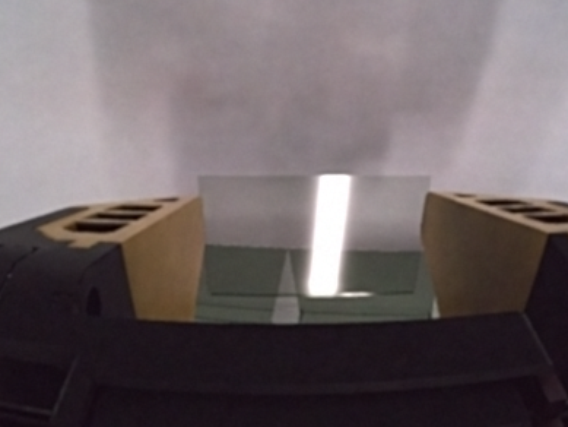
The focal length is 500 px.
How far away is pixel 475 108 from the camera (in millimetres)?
150

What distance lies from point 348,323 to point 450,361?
0.037 ft

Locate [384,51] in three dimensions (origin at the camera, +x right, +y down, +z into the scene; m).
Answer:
(0.030, -0.047, 0.141)

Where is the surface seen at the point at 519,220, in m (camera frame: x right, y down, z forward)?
(0.042, 0.002, 0.084)

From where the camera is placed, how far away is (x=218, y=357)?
4.7 centimetres

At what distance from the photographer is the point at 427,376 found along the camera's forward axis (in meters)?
0.045

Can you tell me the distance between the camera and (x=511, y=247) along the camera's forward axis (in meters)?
0.085

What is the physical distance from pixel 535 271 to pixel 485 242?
0.020 metres

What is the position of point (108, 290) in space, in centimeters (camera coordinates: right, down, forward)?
(-2.4, 1.1, 6.6)

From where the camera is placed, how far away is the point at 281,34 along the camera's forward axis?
14.3cm

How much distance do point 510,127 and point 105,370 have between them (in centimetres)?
14.7

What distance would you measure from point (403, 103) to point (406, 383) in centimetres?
12.2

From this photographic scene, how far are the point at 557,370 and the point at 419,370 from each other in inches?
1.52

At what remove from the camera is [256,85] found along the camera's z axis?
0.157 m

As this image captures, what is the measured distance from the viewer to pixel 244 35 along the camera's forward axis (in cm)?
14.5

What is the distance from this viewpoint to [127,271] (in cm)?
7.5

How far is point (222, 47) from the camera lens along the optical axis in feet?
0.488
